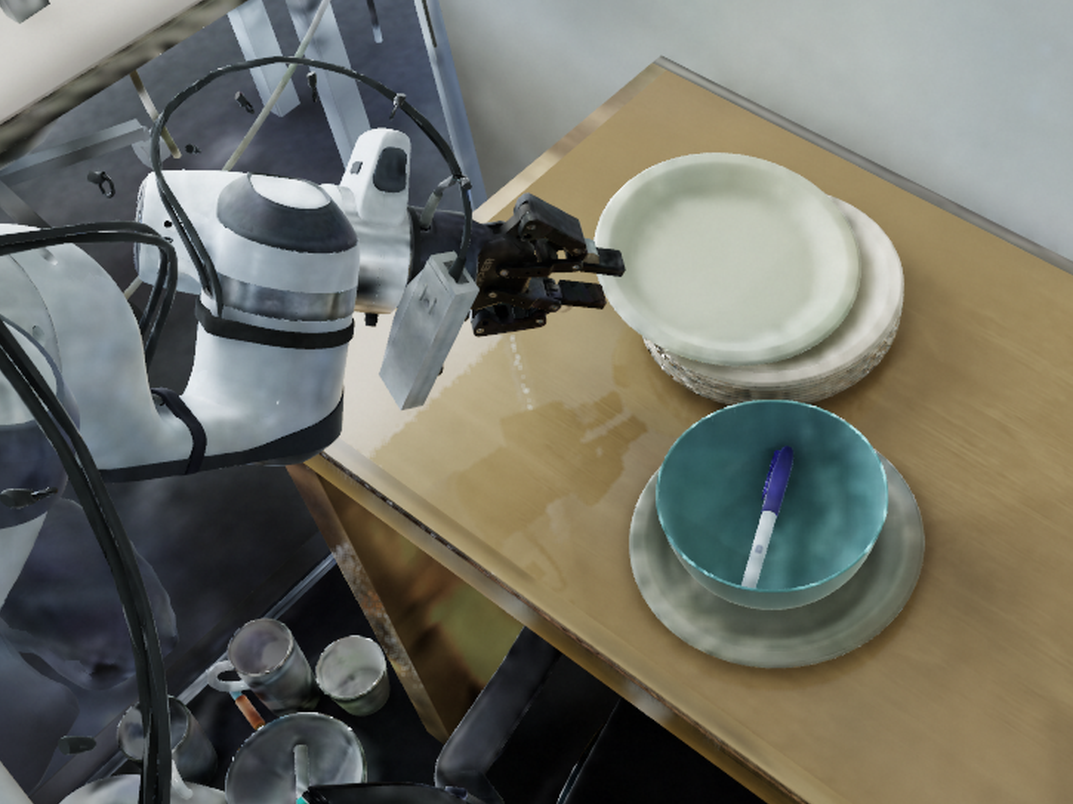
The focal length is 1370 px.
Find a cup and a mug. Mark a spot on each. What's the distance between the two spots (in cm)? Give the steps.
Cup: pixel (348, 658), depth ≈ 190.2 cm
Mug: pixel (259, 649), depth ≈ 185.9 cm
Difference across the image ≈ 11.1 cm
Depth difference = 190.2 - 185.9 = 4.3 cm
Straight-line distance = sqrt(difference across the image^2 + depth difference^2) = sqrt(11.1^2 + 4.3^2) = 11.9 cm
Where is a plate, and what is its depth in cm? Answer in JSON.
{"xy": [687, 280], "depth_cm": 115.0}
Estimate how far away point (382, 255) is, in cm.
96.7
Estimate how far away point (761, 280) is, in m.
1.157
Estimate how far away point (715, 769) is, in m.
1.329
